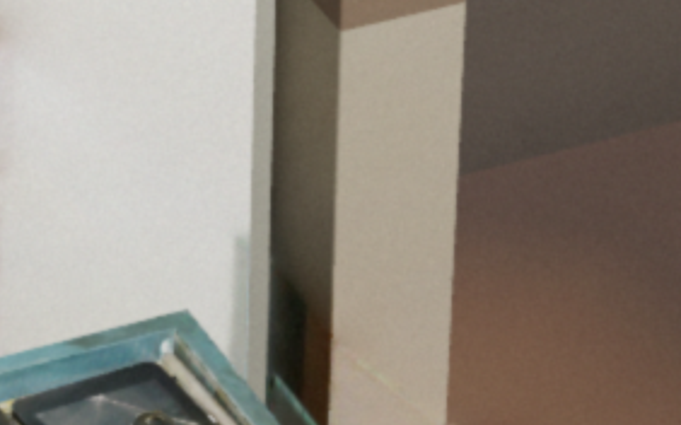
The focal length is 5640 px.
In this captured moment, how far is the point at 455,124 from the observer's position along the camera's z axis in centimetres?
379.8

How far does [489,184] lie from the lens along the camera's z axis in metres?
3.843

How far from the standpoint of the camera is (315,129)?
378.8cm

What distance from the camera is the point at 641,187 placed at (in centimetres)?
390.8

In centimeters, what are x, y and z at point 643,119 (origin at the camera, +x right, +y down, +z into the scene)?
(20.8, -6.4, 387.7)

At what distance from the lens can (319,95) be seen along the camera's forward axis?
376.7cm

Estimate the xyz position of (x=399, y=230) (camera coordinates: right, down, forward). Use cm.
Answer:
(4.0, 1.2, 382.5)

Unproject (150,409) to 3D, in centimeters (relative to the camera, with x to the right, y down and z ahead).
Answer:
(-12.6, 13.0, 374.4)

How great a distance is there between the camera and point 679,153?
12.823 ft

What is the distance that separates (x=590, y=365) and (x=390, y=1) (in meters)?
0.385

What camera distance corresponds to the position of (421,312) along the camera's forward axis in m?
3.873

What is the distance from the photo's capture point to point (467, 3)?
3751mm

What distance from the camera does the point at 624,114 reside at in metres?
3.866
